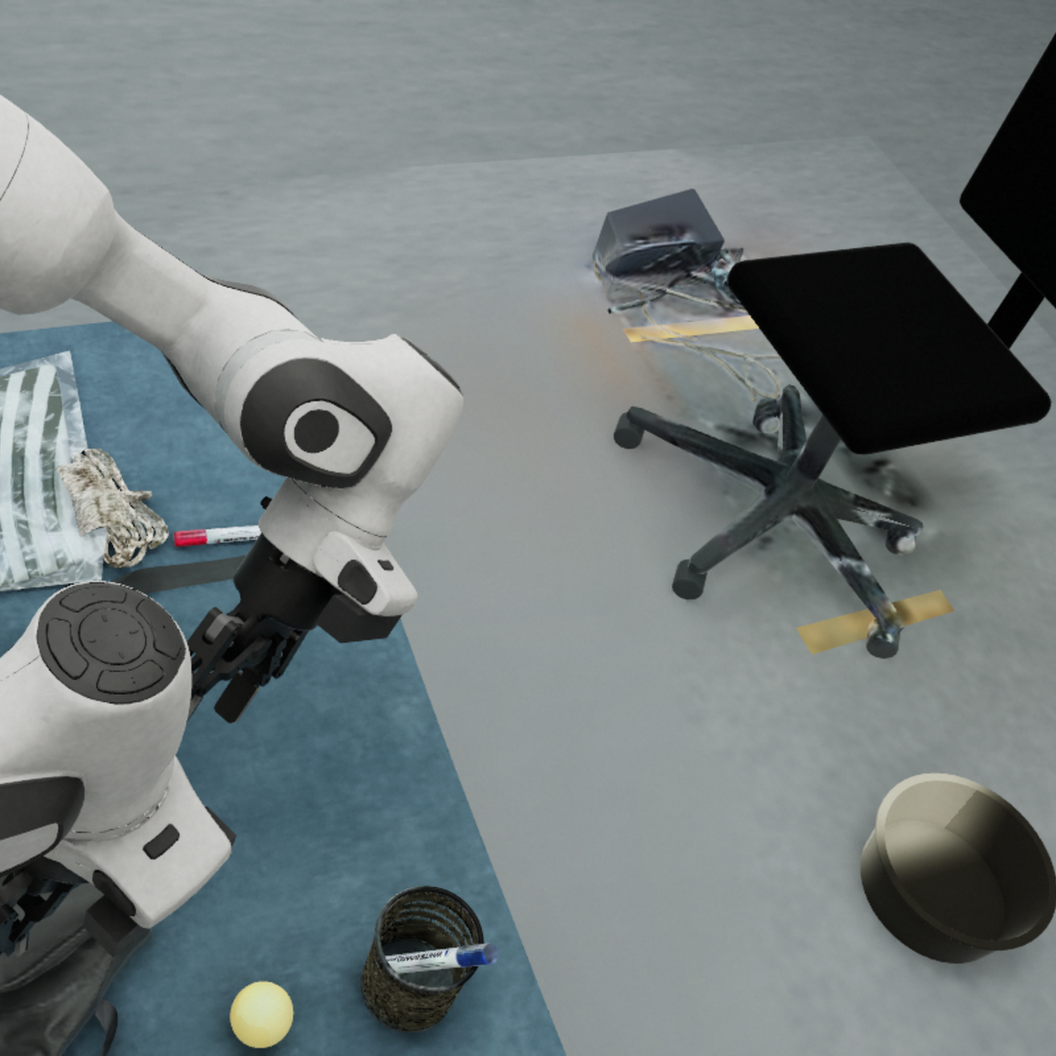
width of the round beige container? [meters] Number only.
0.30

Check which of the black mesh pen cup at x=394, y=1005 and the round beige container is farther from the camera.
round beige container

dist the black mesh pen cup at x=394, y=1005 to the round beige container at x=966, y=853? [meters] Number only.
1.48

